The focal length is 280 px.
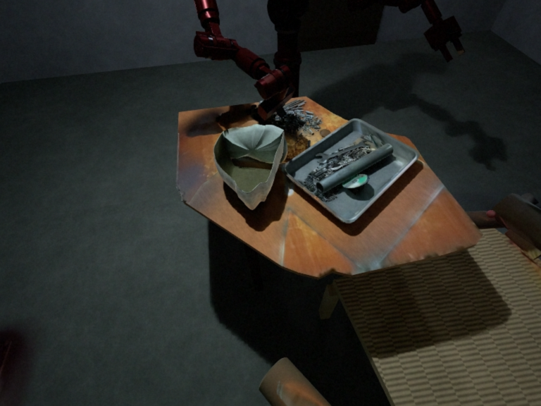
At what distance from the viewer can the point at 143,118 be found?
92.76 inches

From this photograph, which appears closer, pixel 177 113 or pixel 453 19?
pixel 453 19

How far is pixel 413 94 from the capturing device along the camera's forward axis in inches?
94.45

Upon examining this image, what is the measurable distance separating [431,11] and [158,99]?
2179 mm

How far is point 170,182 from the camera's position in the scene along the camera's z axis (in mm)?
1911

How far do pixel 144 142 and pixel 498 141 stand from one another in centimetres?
264.0

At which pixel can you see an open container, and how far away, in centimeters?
[236, 146], 93.3 centimeters

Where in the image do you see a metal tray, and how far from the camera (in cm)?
(347, 208), 86.6 cm

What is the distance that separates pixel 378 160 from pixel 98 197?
1.777m

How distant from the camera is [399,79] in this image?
100.48 inches

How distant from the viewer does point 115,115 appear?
7.885ft

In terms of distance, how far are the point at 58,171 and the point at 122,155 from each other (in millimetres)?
452

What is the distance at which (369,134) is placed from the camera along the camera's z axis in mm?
1045

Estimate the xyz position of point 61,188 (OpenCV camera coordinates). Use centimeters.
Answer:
(-144.2, -10.0, 191.8)

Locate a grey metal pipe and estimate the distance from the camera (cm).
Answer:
[338,177], 88.0 cm

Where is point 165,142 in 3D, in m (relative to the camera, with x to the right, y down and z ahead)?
(-0.815, -0.475, 2.165)

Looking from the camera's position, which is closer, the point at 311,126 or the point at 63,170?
the point at 311,126

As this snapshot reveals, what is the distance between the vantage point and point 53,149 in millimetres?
2165

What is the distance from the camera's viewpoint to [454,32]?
1.107 m

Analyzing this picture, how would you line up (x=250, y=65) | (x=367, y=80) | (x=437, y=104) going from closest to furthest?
1. (x=250, y=65)
2. (x=437, y=104)
3. (x=367, y=80)
